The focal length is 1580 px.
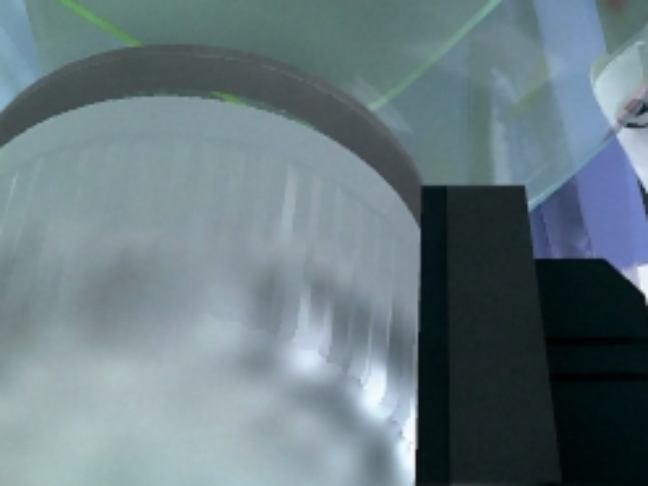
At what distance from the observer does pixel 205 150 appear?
0.094m

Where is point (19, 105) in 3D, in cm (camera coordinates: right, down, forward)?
(-1.9, -0.9, 10.4)

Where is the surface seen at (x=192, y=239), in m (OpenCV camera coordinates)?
(-0.007, 0.000, 0.089)

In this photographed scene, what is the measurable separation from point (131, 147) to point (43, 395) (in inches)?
0.60

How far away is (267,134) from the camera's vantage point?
9.6 cm

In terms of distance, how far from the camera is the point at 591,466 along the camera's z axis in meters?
0.078

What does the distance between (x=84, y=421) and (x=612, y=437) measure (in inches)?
1.22

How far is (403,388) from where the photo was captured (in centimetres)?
9.3

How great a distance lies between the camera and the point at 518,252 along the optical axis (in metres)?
0.091

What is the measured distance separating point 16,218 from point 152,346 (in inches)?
0.50

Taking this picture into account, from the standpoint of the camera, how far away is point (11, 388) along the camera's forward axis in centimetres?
9.1

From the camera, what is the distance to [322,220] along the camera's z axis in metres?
0.094

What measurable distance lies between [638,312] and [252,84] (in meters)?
0.028

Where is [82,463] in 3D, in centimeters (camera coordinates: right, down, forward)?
(-1.4, 1.3, 9.5)

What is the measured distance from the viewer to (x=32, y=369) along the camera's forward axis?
0.089m

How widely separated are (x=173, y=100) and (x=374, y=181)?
1.3 centimetres

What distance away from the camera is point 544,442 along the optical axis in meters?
0.073
